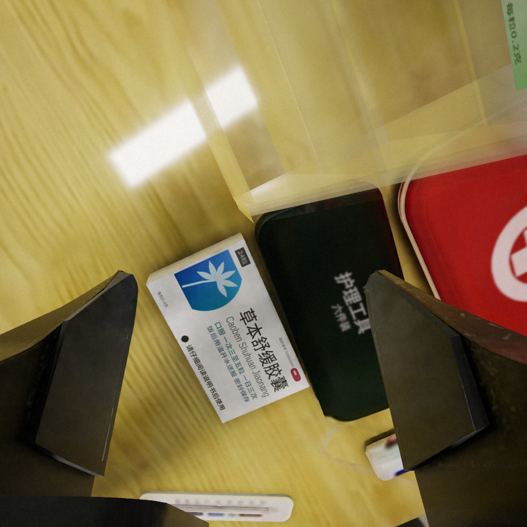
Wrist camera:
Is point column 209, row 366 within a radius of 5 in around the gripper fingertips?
No

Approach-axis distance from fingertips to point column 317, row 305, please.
2.3 in

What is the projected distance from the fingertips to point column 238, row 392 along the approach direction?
0.6 in

